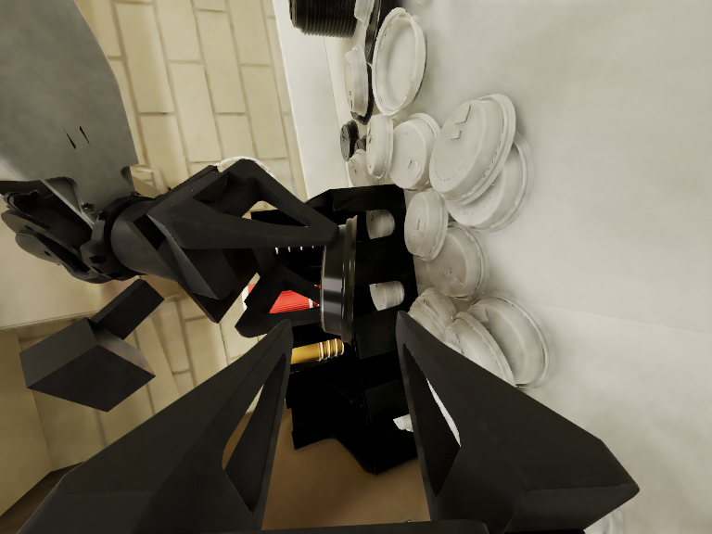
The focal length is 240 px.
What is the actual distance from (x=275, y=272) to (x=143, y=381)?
112 millimetres

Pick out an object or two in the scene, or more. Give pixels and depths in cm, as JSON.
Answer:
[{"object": "black lid", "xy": [331, 282], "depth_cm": 12.6}, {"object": "white lid", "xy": [461, 247], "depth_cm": 22.4}]

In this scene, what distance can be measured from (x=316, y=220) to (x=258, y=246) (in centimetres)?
3.5

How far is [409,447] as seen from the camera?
36.0 cm

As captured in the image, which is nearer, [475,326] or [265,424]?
[265,424]

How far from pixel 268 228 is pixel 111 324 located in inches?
4.14

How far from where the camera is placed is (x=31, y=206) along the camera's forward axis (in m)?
0.164

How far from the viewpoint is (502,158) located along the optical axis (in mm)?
167

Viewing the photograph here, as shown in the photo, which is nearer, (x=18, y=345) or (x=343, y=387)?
(x=343, y=387)

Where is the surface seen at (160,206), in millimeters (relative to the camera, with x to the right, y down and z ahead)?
(-95, -30, 118)

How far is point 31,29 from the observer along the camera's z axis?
137 mm

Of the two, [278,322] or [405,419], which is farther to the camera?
[405,419]

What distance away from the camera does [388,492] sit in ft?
1.047

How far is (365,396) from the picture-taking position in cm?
33.6

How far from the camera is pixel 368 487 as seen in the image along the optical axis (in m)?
0.331

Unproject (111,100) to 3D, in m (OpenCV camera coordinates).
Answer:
(-0.175, -0.119, 0.172)

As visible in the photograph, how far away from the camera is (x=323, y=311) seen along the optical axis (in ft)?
0.428

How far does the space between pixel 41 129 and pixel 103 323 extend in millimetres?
124
